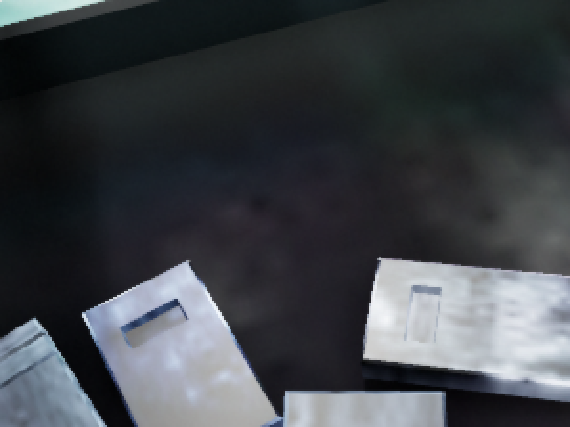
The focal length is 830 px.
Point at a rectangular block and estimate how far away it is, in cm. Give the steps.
Pixel: (408, 343)
Edge pixels: (503, 394), (517, 272)
Size in pixels = √((517 - 503)² + (394 - 272)²) = 123 px
Real size ≈ 1.9 cm
Depth = focal length × real size / size in pixels = 830 × 1.9 / 123 = 12.8 cm
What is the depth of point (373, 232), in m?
0.145
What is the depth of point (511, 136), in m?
0.155
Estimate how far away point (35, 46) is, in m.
0.166
